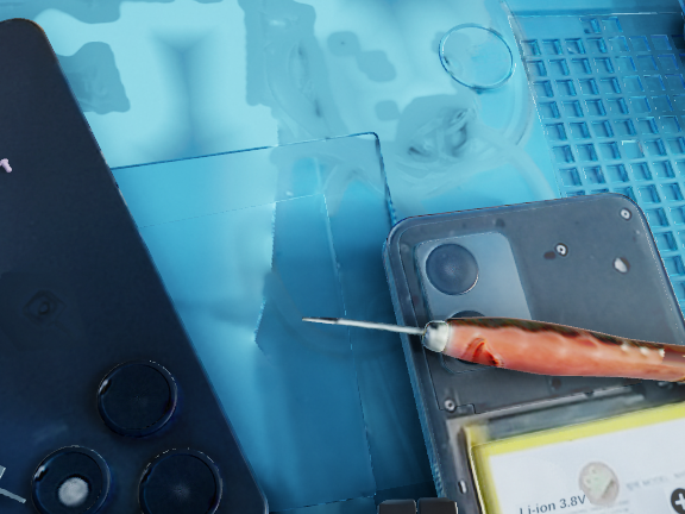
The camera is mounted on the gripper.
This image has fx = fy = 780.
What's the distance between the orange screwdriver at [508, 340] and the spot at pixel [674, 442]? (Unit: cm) Approximately 5.1 cm.
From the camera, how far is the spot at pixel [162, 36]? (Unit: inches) Approximately 9.8 in.
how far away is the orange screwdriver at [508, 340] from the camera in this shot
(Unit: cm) Approximately 18.0 cm.
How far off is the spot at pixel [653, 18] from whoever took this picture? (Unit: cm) Approximately 28.2 cm.
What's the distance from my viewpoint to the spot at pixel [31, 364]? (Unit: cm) Approximately 19.7 cm.
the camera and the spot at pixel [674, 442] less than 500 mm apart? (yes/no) Yes.
